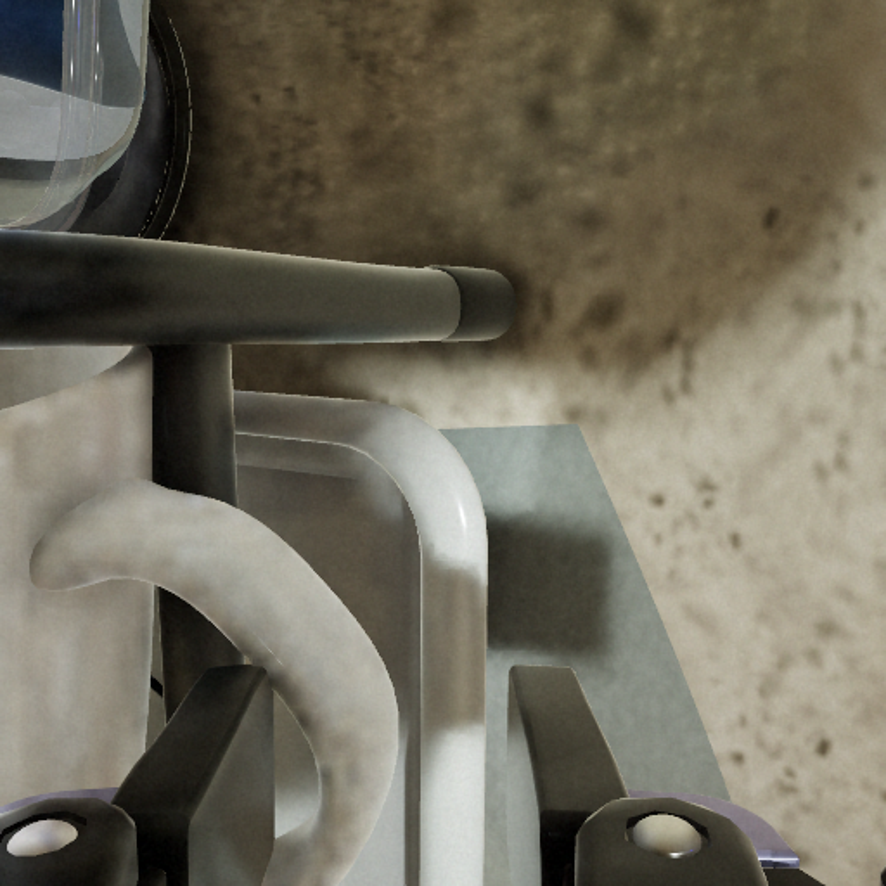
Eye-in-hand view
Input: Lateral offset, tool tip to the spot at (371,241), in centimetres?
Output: 1.0 left
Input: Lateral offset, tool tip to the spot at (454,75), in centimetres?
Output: 0.8 right
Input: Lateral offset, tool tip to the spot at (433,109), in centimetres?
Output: 0.4 right
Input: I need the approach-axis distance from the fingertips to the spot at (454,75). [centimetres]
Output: 10.0
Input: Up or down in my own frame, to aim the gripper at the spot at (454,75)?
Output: up
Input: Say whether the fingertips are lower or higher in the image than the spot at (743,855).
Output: higher
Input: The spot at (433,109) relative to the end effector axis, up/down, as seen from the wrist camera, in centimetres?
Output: 9.7 up
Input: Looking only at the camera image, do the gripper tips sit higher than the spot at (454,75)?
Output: no
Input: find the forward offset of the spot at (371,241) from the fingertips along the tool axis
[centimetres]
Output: 11.1
